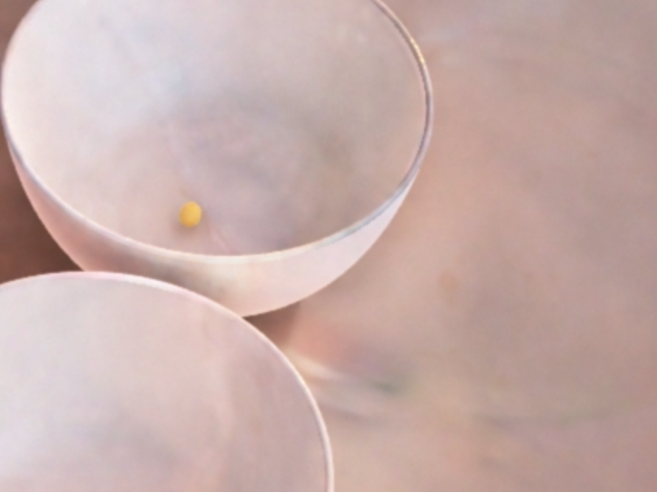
<question>How far away does the small white bowl at (316, 126) sit from the point where this was shot?
[A] 29.3 in
[B] 16.1 in
[C] 53.2 in</question>
<answer>[A] 29.3 in</answer>
<question>What's the camera's distance to the spot at pixel (6, 90)?
[A] 8.5 in
[B] 4.7 in
[C] 15.1 in
[D] 26.9 in</question>
<answer>[D] 26.9 in</answer>
<question>At what distance from the camera does the spot at pixel (340, 207) appear?
[A] 14.8 in
[B] 28.7 in
[C] 3.9 in
[D] 7.6 in</question>
<answer>[B] 28.7 in</answer>
